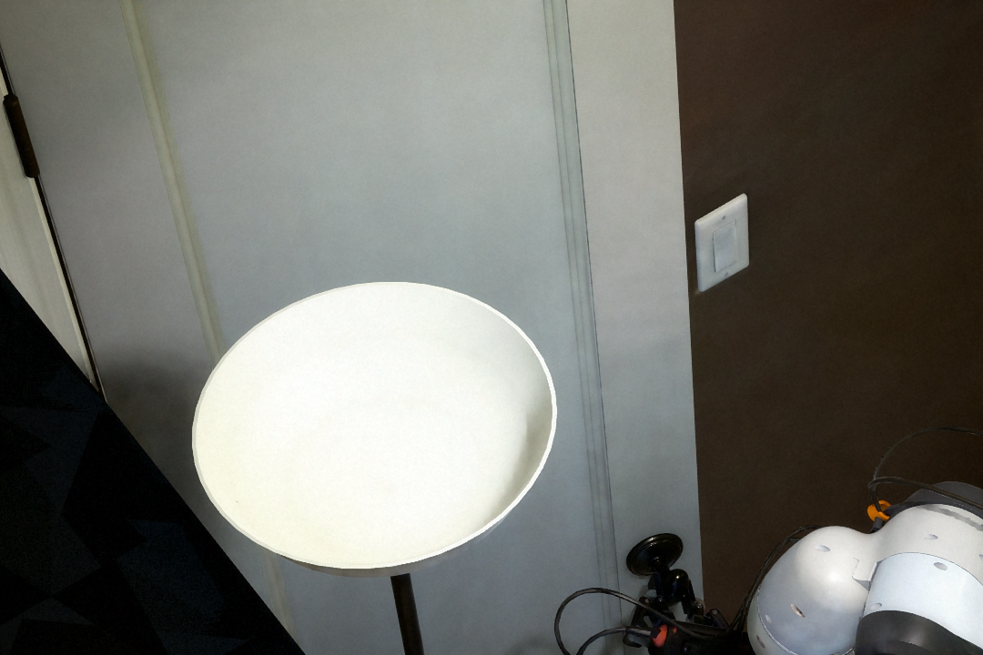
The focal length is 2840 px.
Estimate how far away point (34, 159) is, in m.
2.452
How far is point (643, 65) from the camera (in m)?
2.652
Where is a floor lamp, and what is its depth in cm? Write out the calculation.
Position in the image: (288, 425)
Endpoints: (233, 344), (506, 517)
Span in the image = √((506 − 233)² + (517 − 344)²) = 323 px
Real span ≈ 26.6 cm
Distance = focal length × real span / span in the image = 2840 × 26.6 / 323 = 233.9 cm
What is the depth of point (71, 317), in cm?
262.6
